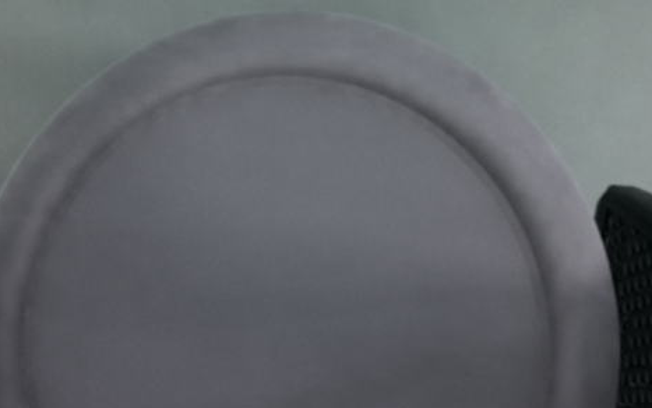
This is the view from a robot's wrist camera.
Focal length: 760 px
**i need the depth for the point at (46, 334)**
6.3 centimetres

**Quick one: depth of the point at (644, 220)?**
7.4 centimetres

**What's the range from the camera to the point at (267, 295)?**
6.3 centimetres

**Can you tell if the point at (64, 326) is more than 15 centimetres away from the camera?**
Nope

**Looking at this photo, what's the depth of the point at (323, 368)?**
6.3 centimetres

